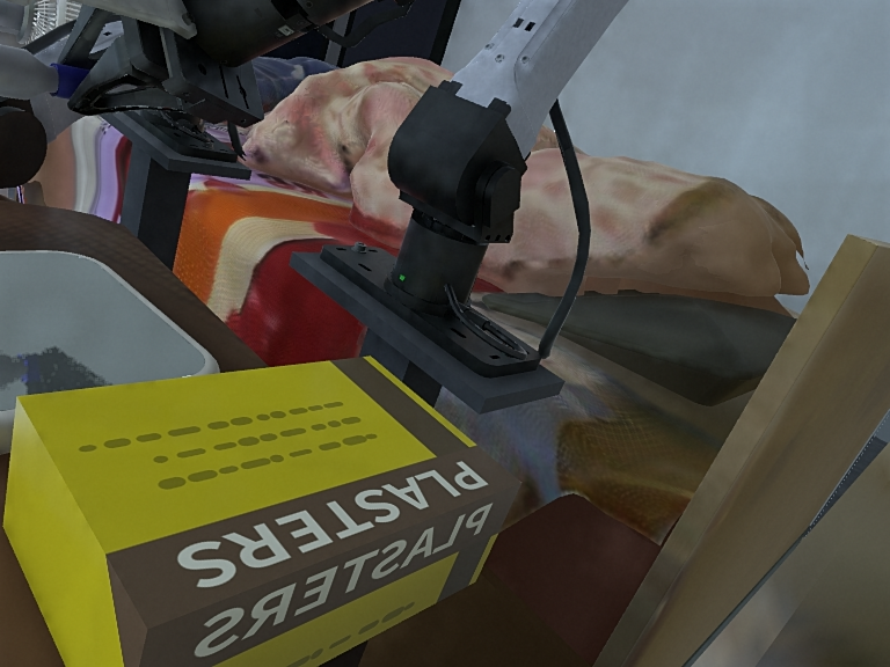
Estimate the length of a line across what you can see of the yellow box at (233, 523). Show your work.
Physical size: about 17.2 cm
Edge pixels: (12, 548), (517, 491)
Size in the image = sqrt((517 - 12)^2 + (548 - 491)^2) = 508 px
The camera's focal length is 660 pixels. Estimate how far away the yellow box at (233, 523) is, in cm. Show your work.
Distance = focal length * physical size / size in the image = 660 * 17.2 / 508 = 22.3 cm
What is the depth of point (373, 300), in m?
0.503
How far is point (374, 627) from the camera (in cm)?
23.7
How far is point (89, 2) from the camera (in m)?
0.286
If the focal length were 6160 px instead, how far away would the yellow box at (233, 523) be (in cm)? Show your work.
Distance = focal length * physical size / size in the image = 6160 * 17.2 / 508 = 208.6 cm
